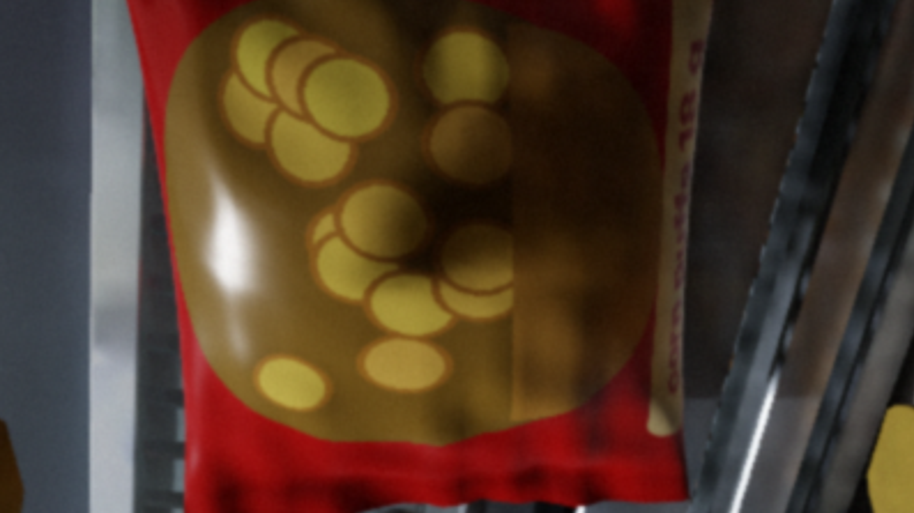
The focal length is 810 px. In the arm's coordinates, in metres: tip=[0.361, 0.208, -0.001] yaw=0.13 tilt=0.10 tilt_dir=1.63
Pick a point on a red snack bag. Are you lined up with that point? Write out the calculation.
Red snack bag: pixel (498, 233)
Where the gripper would land: (450, 359)
Error right in the picture ≈ 0.005 m
Error up in the picture ≈ 0.018 m
Picture right, in the arm's axes = (cos(yaw), sin(yaw)) = (cos(0.13), sin(0.13)) = (0.992, 0.130)
Picture up, in the arm's axes = (-sin(yaw), cos(yaw)) = (-0.130, 0.992)
Move = error right * picture right + error up * picture up = 0.005 * (0.992, 0.130) + 0.018 * (-0.130, 0.992) = (0.003, 0.019) m
Target = tip + move = (0.361, 0.208) + (0.003, 0.019) = (0.364, 0.227) m
Distance to move = sqrt(0.003^2 + 0.019^2) = 0.019 m
Lined up (within 0.02 m)? 0.019 < 0.02, so yes
